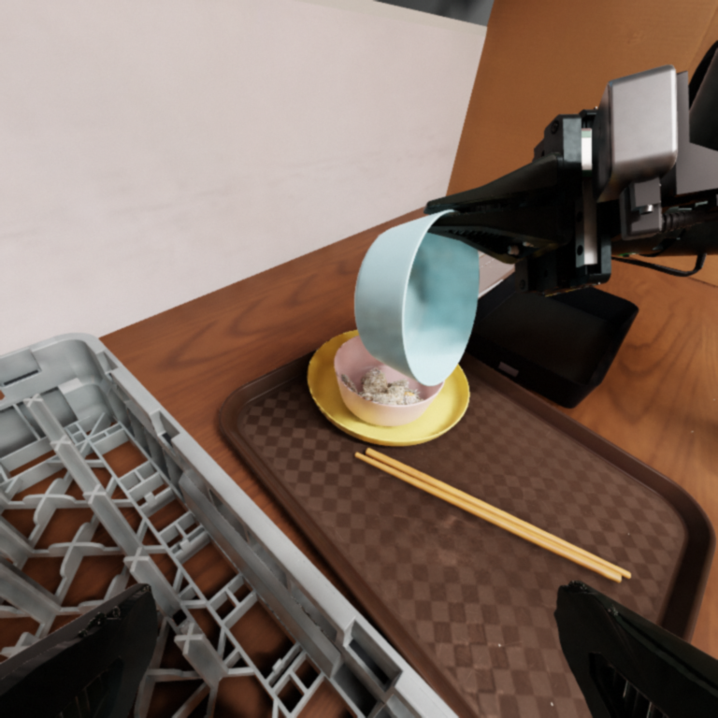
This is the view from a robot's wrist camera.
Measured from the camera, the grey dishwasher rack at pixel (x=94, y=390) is 34.9 centimetres away.
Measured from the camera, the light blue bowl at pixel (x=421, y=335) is 31.6 centimetres away.
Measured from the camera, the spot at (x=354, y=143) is 67.1 centimetres away.
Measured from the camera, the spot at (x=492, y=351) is 47.6 centimetres away.
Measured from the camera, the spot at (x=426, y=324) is 31.8 centimetres away.
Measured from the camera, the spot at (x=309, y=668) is 24.6 centimetres away.
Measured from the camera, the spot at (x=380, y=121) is 69.7 centimetres away.
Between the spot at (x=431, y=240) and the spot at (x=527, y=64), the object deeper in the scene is the spot at (x=527, y=64).
